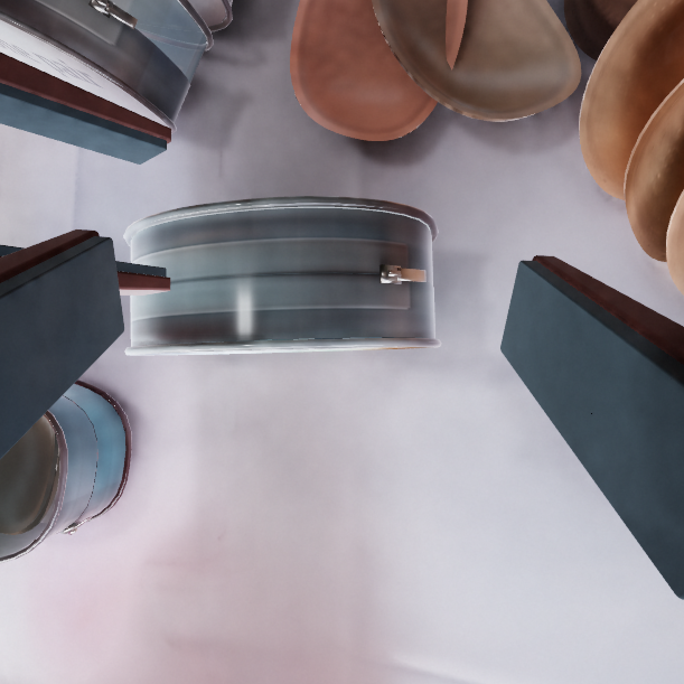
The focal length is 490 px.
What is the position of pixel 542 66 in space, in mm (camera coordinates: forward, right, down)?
(274, 110, -152)

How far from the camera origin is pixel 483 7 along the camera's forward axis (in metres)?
0.289

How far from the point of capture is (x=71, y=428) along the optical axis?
0.964 feet

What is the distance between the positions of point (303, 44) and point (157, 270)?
198 mm

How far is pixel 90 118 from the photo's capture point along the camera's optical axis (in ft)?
0.472

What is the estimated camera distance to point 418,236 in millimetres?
222

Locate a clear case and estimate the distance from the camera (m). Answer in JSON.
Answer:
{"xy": [350, 294], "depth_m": 0.202}

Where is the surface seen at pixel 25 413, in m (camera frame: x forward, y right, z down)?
(0.067, -0.043, 0.010)

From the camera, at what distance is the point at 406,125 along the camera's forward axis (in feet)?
0.911

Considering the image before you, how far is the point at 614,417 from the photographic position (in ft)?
0.204

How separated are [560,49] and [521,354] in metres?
0.256

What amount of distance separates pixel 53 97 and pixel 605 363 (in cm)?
15.2

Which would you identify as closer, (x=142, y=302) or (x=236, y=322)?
(x=236, y=322)

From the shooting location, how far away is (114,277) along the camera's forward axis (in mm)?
93

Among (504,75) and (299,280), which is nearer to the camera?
(299,280)

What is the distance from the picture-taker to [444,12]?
0.289 meters

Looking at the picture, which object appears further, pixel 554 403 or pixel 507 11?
pixel 507 11

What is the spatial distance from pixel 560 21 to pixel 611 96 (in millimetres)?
58
